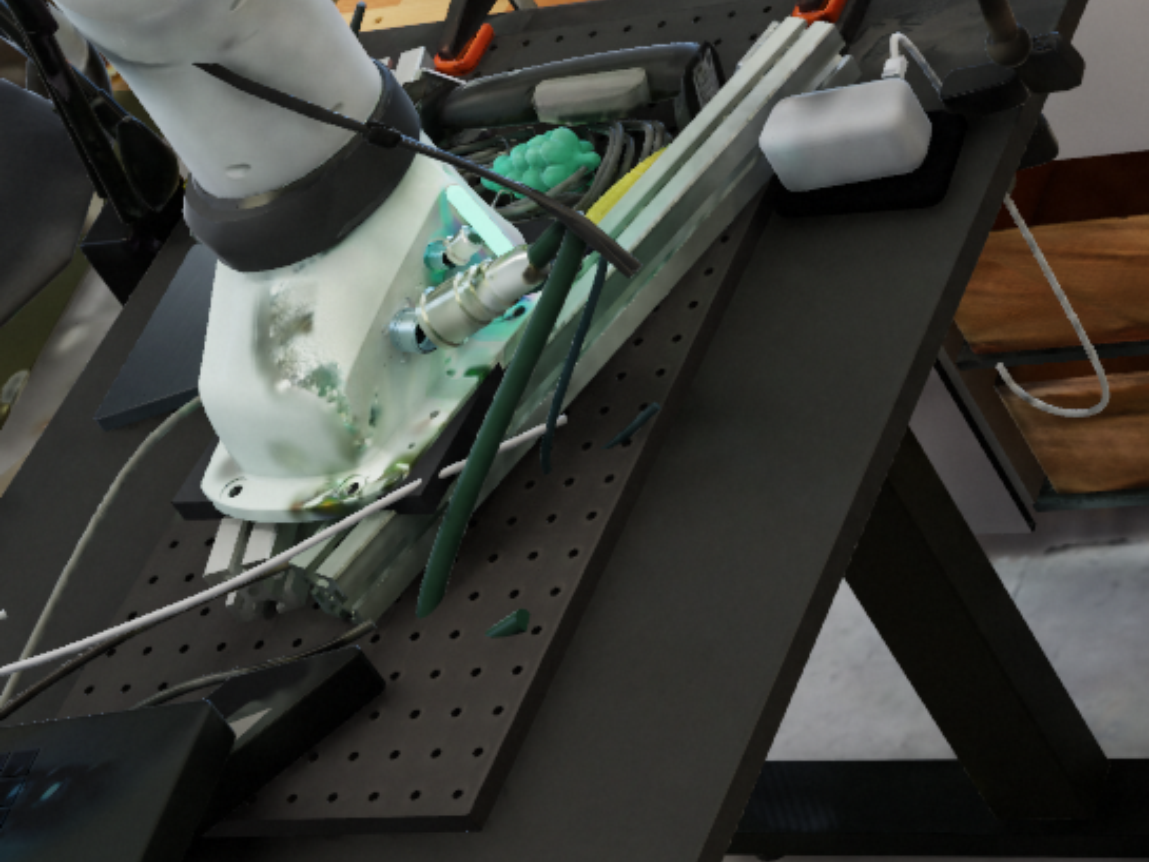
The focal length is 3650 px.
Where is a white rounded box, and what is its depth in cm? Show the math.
Pixel: (823, 144)
Edges: (763, 149), (929, 120)
Apparent size = √((929 - 763)² + (149 - 120)²) = 169 px
Actual size ≈ 9.3 cm
Distance = focal length × actual size / apparent size = 3650 × 9.3 / 169 = 200.9 cm
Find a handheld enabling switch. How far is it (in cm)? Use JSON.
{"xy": [559, 100], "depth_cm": 211.8}
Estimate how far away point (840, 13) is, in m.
2.15
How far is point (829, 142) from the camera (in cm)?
200.2
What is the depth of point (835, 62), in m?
2.10
